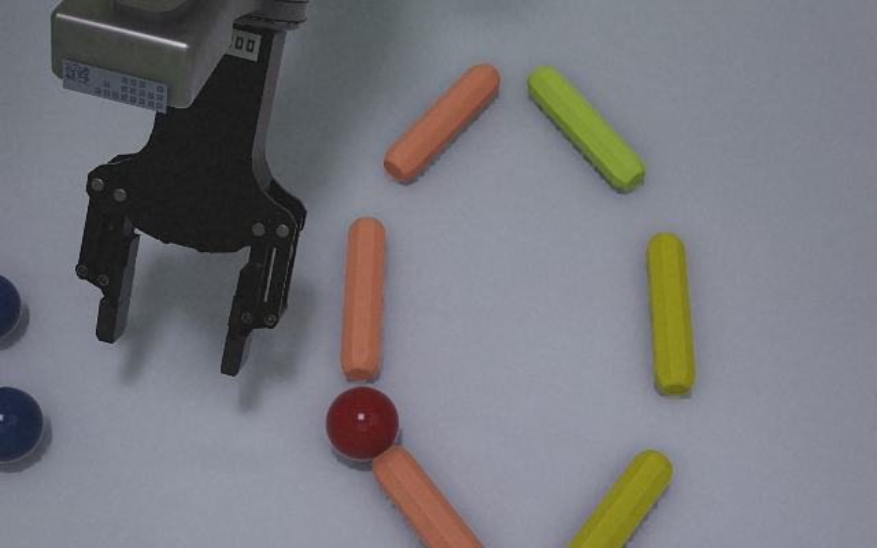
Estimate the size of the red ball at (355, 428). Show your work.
Physical size ~ 3.3 cm
Edges: (335, 449), (388, 397)
Size in pixels = sqrt((388 - 335)**2 + (449 - 397)**2) = 74 px
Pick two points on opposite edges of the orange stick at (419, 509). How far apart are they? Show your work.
Physical size ~ 2.0 cm
Edges: (407, 520), (441, 493)
Size in pixels = sqrt((441 - 407)**2 + (520 - 493)**2) = 43 px
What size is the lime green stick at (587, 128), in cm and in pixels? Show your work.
Physical size ~ 8.5 cm
Edges: (533, 70), (638, 183)
Size in pixels = sqrt((638 - 533)**2 + (183 - 70)**2) = 154 px
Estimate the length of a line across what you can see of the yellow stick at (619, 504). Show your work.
Physical size ~ 1.9 cm
Edges: (606, 494), (640, 520)
Size in pixels = sqrt((640 - 606)**2 + (520 - 494)**2) = 43 px
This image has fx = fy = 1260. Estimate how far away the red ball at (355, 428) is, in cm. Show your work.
Distance from the camera = focal length * physical size / size in pixels = 1260 * 3.3 / 74 = 56.2 cm
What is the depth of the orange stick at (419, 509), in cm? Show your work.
Distance from the camera = focal length * physical size / size in pixels = 1260 * 2.0 / 43 = 58.6 cm
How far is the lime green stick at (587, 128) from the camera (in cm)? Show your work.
Distance from the camera = focal length * physical size / size in pixels = 1260 * 8.5 / 154 = 69.5 cm
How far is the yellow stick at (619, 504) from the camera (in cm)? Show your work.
Distance from the camera = focal length * physical size / size in pixels = 1260 * 1.9 / 43 = 55.7 cm
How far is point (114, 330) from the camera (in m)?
0.551
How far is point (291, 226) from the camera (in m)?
0.524
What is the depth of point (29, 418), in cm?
55.8
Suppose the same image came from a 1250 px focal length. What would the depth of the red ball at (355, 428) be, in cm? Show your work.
Distance from the camera = focal length * physical size / size in pixels = 1250 * 3.3 / 74 = 55.7 cm
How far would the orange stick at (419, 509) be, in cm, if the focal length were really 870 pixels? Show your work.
Distance from the camera = focal length * physical size / size in pixels = 870 * 2.0 / 43 = 40.5 cm
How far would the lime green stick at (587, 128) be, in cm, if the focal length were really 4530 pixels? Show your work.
Distance from the camera = focal length * physical size / size in pixels = 4530 * 8.5 / 154 = 250.0 cm
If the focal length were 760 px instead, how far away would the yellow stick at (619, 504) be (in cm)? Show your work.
Distance from the camera = focal length * physical size / size in pixels = 760 * 1.9 / 43 = 33.6 cm
